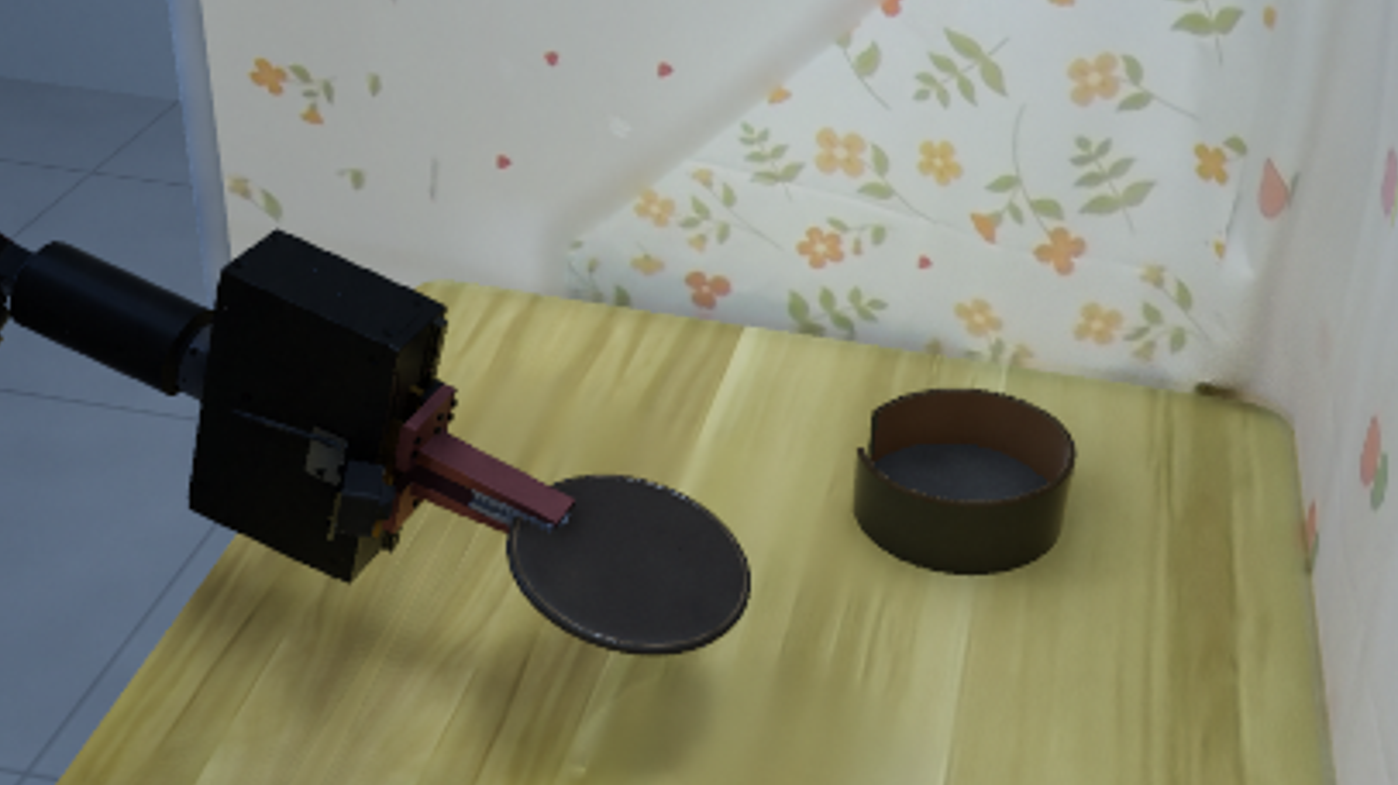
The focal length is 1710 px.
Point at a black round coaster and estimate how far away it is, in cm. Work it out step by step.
Location: (655, 590)
Opposite edges: (510, 525), (747, 604)
Apparent size = sqrt((747 - 510)^2 + (604 - 525)^2) = 250 px
True size: about 11.1 cm
Distance = focal length * true size / apparent size = 1710 * 11.1 / 250 = 75.9 cm
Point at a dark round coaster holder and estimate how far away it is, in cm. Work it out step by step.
Location: (993, 463)
Opposite edges: (854, 482), (1070, 482)
Apparent size = 1070 - 854 = 216 px
True size: about 11.6 cm
Distance = focal length * true size / apparent size = 1710 * 11.6 / 216 = 91.8 cm
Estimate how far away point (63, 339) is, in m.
0.781
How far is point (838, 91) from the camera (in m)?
1.044
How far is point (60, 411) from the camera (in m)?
2.223
